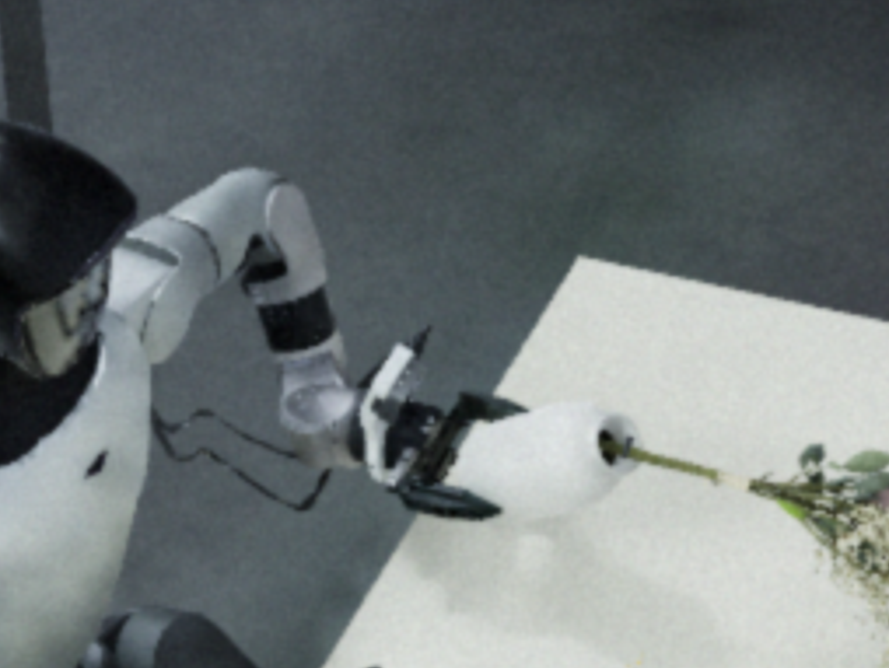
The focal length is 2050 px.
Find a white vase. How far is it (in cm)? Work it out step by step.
Location: (495, 470)
Endpoints: (537, 409), (563, 513)
Size in the image = √((563 − 537)² + (513 − 409)²) = 107 px
Real size ≈ 7.8 cm
Depth = focal length × real size / size in the image = 2050 × 7.8 / 107 = 149.4 cm
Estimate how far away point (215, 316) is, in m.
3.03
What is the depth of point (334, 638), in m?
2.53
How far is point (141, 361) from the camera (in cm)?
138.7
